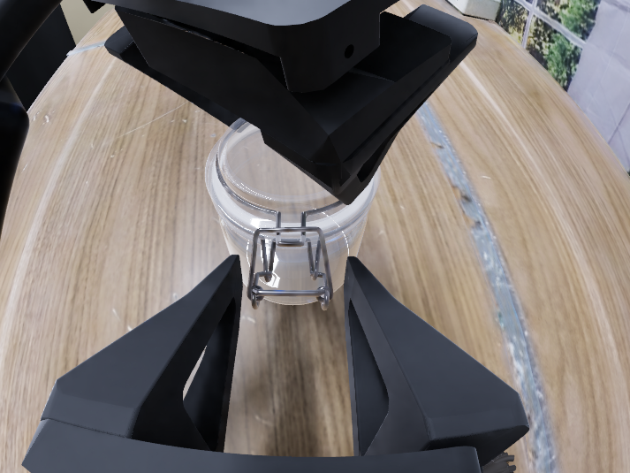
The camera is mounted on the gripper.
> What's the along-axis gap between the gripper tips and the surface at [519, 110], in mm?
About 262mm
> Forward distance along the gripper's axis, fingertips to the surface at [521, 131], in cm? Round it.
About 23cm
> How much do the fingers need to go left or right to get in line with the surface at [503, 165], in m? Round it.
0.18m right
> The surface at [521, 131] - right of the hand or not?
Yes
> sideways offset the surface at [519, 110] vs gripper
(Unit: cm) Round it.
25cm right
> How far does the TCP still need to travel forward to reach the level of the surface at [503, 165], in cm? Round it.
About 17cm
